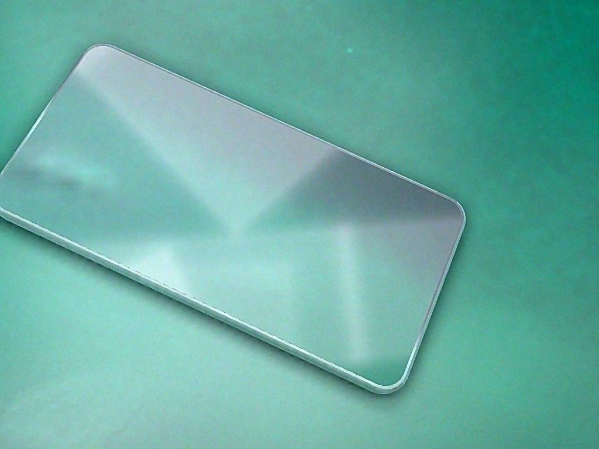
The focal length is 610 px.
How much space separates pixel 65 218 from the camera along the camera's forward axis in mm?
195

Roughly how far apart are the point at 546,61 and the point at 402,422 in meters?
0.152

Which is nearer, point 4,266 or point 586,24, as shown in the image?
point 4,266

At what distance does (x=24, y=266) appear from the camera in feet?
0.650

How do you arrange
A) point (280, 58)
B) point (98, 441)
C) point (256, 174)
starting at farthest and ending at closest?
point (280, 58), point (256, 174), point (98, 441)

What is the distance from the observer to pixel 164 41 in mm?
229

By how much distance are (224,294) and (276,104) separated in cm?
7.6

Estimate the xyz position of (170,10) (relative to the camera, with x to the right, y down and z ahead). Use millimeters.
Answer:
(-50, -82, 234)

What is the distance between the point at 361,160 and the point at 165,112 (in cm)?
7.0

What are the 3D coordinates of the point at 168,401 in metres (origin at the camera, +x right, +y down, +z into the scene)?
(-0.041, 0.055, 0.189)

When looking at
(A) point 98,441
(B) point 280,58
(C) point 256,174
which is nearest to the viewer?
(A) point 98,441

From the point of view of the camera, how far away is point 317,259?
0.199 m

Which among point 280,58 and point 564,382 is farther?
point 280,58

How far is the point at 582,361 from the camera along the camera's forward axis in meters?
0.206

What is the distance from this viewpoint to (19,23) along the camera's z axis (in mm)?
226

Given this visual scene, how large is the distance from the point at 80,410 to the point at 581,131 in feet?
0.672

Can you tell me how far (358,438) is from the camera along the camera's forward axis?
191mm

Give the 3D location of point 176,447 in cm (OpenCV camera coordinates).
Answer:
(-3.8, 6.8, 18.5)

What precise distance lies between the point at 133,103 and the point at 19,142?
0.139 ft

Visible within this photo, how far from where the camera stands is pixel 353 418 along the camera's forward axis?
0.633 feet

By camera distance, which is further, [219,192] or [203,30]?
[203,30]

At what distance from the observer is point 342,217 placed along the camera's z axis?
0.204 meters

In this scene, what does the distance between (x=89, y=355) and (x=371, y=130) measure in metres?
0.125
